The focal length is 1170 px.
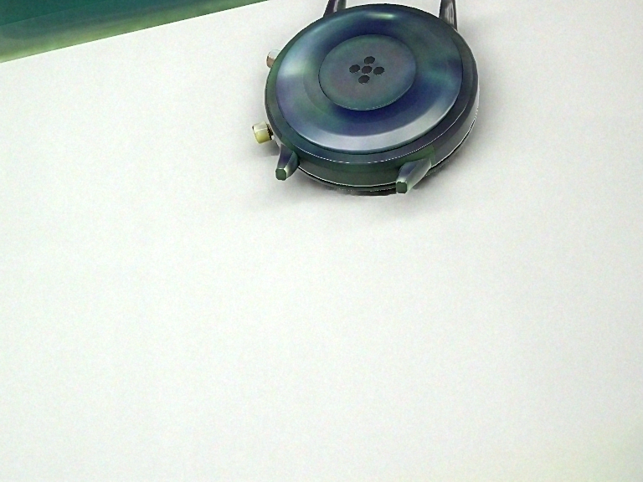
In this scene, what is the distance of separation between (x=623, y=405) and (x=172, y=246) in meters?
0.107

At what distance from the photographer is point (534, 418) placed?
0.234 m

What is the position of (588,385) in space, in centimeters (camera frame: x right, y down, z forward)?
(5.4, 2.9, 23.6)

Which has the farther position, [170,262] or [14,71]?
[14,71]

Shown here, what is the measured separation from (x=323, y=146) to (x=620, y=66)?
0.246 feet

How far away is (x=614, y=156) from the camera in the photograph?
10.43 inches

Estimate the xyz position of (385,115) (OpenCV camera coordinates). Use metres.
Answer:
(0.014, -0.028, 0.263)

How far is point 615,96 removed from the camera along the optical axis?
0.274 m

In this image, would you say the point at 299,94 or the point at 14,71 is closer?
the point at 299,94

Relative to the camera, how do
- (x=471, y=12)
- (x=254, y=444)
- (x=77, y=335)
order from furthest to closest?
1. (x=471, y=12)
2. (x=77, y=335)
3. (x=254, y=444)

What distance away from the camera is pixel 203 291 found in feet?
0.863

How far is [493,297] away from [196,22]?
115mm

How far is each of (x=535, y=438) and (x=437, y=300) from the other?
3.8cm

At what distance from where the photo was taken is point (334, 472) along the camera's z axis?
235mm

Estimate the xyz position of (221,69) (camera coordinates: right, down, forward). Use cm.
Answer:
(-2.6, -4.4, 29.8)

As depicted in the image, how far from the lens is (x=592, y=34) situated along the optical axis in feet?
0.935

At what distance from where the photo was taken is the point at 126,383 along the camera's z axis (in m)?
0.253

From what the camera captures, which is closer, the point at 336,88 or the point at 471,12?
the point at 336,88

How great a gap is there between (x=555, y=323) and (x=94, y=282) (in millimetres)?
104

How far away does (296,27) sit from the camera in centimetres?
30.2

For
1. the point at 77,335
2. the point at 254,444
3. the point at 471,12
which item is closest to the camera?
the point at 254,444

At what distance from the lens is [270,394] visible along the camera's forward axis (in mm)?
246

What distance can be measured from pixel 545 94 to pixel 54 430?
136mm
